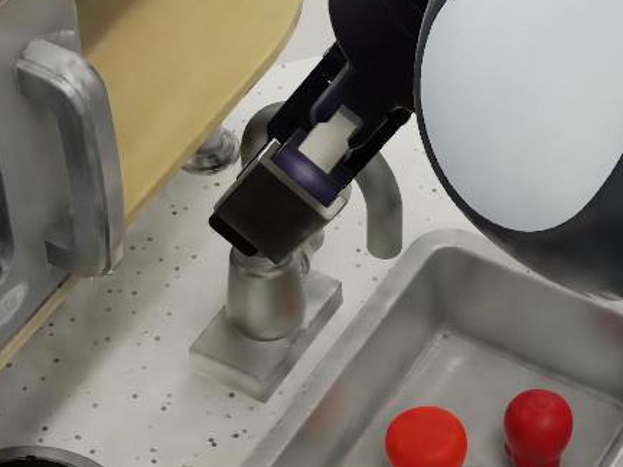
### Find the depth of the red toy bell pepper at column 540, row 450. Answer in mm.
Looks like 1126 millimetres.

### Is it the spot at pixel column 480, row 170 or the tap spout at column 388, row 221 that's closer to the camera?
The spot at pixel column 480, row 170 is closer.

### How far is the red tomato at column 414, row 437 located from the tap spout at column 388, row 221, in mm?
Straight line: 177 millimetres.

